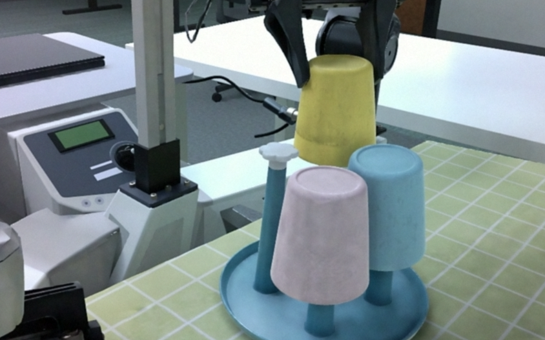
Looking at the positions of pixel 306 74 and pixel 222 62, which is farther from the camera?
pixel 222 62

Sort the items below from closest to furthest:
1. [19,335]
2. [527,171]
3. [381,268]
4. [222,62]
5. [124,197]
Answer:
[19,335], [381,268], [124,197], [527,171], [222,62]

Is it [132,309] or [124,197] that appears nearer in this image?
[132,309]

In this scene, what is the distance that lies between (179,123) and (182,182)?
77.1 centimetres

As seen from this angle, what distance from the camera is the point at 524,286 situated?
1.842 ft

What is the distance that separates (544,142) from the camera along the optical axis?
907 millimetres

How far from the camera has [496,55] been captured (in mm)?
1423

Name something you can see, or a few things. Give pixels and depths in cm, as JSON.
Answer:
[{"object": "pink cup", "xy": [325, 257], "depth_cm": 41.5}]

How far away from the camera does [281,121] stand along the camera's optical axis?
1857 millimetres

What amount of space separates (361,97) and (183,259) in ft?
0.77

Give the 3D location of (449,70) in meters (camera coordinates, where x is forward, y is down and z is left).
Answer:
(1.276, -0.212, -0.376)

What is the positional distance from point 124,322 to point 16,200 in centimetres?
38.2

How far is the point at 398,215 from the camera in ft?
1.50

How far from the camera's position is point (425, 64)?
1315 millimetres

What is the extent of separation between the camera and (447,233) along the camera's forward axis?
0.65m

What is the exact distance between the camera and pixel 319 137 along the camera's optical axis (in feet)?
1.67

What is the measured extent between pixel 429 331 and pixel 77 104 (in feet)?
1.84

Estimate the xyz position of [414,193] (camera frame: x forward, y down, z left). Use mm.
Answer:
(456, 18, -108)
